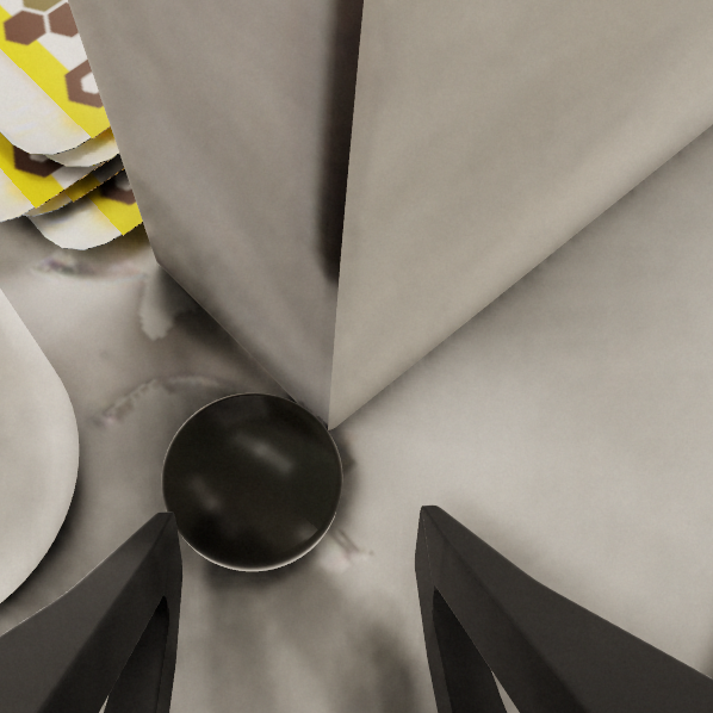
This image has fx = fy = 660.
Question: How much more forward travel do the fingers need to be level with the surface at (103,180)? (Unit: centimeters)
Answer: 7 cm

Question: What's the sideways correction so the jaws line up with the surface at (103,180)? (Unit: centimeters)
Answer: left: 4 cm

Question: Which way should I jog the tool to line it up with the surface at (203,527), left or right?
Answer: left

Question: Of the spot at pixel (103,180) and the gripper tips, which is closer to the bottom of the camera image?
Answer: the gripper tips

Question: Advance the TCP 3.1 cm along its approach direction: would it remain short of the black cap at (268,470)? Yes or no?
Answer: no

